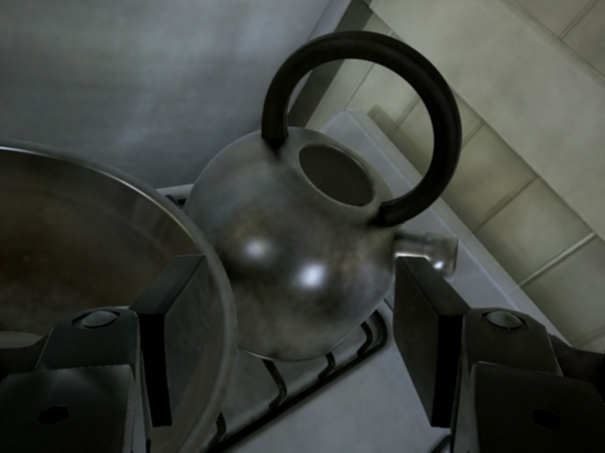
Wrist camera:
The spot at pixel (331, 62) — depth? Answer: 64.4 centimetres
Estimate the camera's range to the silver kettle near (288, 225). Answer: 29.7 centimetres
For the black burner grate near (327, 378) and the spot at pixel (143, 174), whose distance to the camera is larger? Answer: the spot at pixel (143, 174)
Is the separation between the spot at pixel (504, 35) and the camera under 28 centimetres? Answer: no
